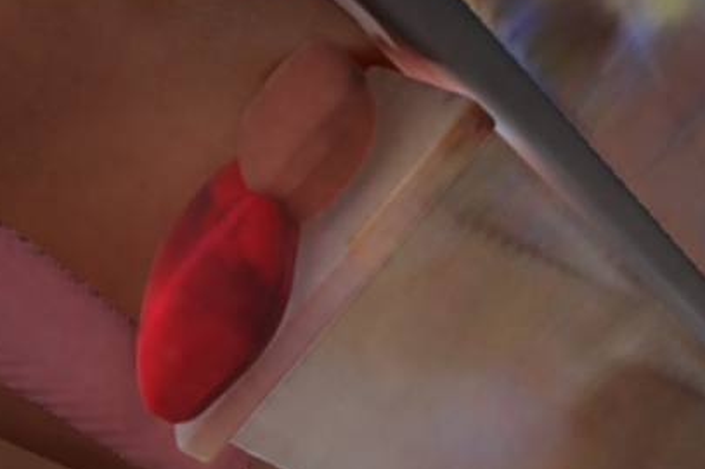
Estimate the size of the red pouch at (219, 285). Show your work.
Actual size ≈ 15.0 cm
Edges: (154, 416), (264, 195)
Size in the image = √((264 − 154)² + (416 − 195)²) = 247 px
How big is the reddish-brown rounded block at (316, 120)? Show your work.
Actual size ≈ 11.1 cm
Edges: (260, 195), (358, 65)
Size in the image = √((358 − 260)² + (195 − 65)²) = 163 px
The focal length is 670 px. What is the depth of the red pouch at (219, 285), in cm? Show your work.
Depth = focal length × actual size / size in the image = 670 × 15.0 / 247 = 40.7 cm
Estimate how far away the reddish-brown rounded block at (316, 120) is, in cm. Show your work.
Depth = focal length × actual size / size in the image = 670 × 11.1 / 163 = 45.6 cm
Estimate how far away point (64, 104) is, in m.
0.548
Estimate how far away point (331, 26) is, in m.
0.598
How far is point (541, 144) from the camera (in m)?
0.456
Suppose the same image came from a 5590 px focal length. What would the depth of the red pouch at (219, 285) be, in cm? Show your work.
Depth = focal length × actual size / size in the image = 5590 × 15.0 / 247 = 339.5 cm
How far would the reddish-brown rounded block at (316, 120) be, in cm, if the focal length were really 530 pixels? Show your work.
Depth = focal length × actual size / size in the image = 530 × 11.1 / 163 = 36.1 cm
